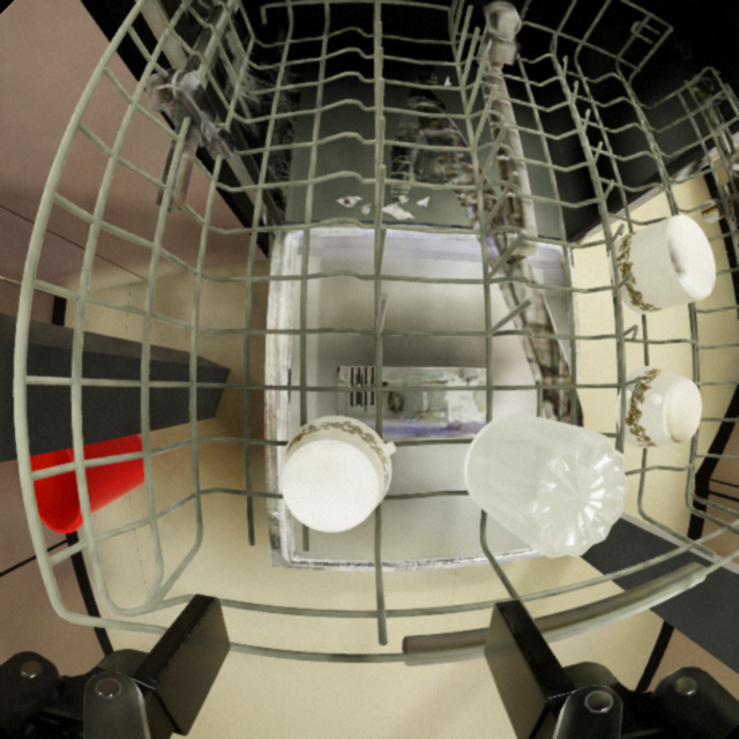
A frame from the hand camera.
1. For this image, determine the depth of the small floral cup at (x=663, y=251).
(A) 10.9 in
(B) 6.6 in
B
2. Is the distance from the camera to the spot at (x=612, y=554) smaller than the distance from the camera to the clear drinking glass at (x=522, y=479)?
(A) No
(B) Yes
A
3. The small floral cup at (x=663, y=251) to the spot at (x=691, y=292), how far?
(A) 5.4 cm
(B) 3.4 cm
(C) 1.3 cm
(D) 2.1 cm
B
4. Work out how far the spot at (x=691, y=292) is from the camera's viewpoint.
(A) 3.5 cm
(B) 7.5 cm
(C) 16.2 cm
C
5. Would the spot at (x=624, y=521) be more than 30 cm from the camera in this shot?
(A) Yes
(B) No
A
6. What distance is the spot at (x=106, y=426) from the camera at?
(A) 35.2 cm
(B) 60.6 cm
A
